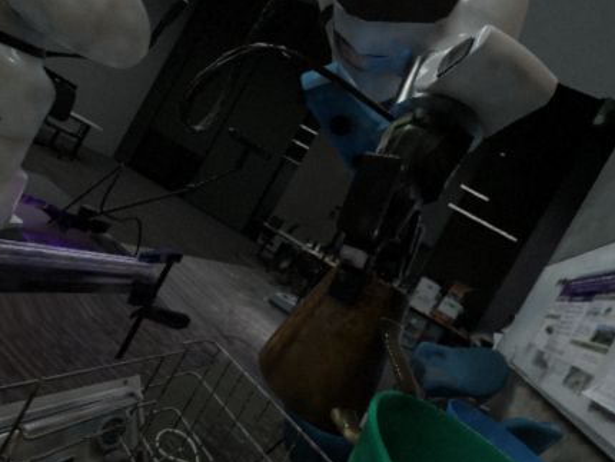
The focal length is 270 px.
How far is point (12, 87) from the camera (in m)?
0.33
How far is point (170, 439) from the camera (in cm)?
109.7
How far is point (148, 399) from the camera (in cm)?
121.1
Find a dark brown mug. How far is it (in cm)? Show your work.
Pixel: (301, 359)
Opposite edges: (298, 415), (410, 297)
Span in the image = sqrt((410 - 298)^2 + (415 - 297)^2) = 163 px
Real span ≈ 11.3 cm
Distance from the camera = focal length * real span / span in the image = 270 * 11.3 / 163 = 18.7 cm
